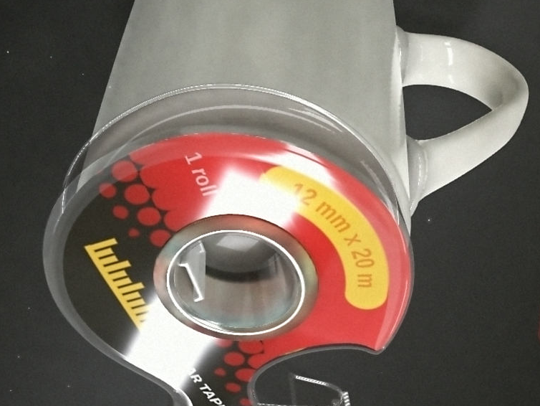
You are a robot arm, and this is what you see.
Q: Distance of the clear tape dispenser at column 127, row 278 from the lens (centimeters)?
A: 13.3 cm
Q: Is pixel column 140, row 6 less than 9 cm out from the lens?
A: Nope
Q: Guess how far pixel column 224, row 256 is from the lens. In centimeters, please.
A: 15.1 cm
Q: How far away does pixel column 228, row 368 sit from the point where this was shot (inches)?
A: 5.8 in
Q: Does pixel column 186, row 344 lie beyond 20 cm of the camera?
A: Nope
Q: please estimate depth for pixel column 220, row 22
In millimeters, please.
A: 146 mm
